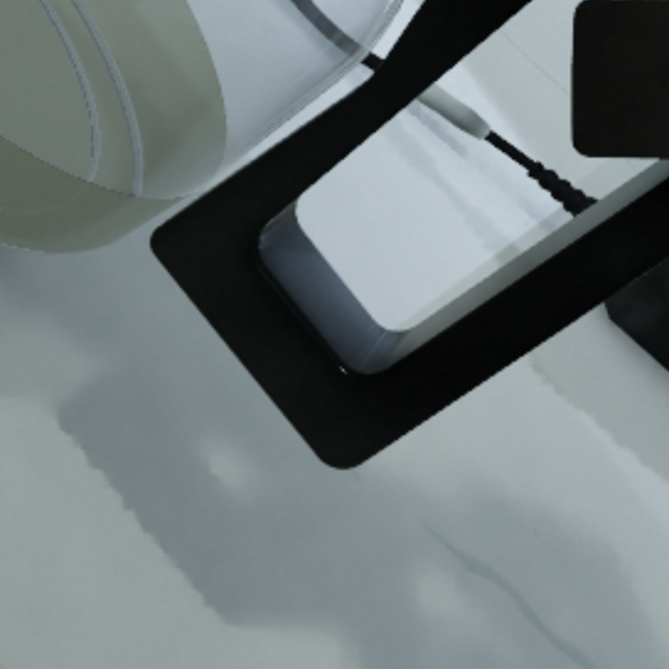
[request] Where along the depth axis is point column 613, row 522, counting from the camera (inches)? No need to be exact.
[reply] 20
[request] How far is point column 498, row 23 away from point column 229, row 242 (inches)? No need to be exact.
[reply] 2
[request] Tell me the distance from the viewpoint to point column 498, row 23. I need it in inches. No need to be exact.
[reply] 10
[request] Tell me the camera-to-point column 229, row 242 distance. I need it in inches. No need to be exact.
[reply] 11
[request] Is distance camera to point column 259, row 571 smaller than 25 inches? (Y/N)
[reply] Y
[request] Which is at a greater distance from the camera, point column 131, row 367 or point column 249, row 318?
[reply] point column 131, row 367
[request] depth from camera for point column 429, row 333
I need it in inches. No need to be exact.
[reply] 11
